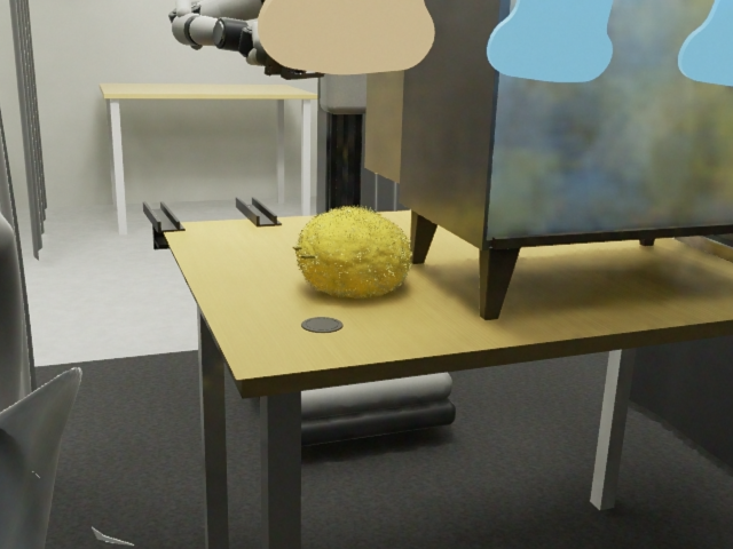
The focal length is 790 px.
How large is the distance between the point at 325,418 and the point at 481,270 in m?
1.130

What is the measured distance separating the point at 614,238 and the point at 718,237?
459 mm

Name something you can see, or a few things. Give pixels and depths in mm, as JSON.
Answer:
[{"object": "fuzzy yellow ball", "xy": [373, 253], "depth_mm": 1047}]

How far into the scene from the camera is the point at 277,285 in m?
1.125

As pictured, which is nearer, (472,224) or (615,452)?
(472,224)

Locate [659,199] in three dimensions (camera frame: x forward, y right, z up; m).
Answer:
(1.047, 0.388, 0.100)

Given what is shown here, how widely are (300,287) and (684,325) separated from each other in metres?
0.514

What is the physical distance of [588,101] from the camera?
3.174ft

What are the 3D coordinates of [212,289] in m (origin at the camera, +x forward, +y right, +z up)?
(1.097, -0.212, -0.021)

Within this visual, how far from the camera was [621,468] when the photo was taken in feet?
6.801

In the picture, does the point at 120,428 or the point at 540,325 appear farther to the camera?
the point at 120,428

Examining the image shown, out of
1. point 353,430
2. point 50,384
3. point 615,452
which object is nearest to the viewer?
point 50,384

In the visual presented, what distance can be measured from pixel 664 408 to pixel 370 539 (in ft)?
3.328

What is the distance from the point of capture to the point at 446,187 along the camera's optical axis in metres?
1.064

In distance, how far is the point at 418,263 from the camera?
1.243 m

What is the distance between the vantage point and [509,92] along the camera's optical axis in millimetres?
928

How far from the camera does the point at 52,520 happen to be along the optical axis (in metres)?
1.795

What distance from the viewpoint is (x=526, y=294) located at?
3.665ft
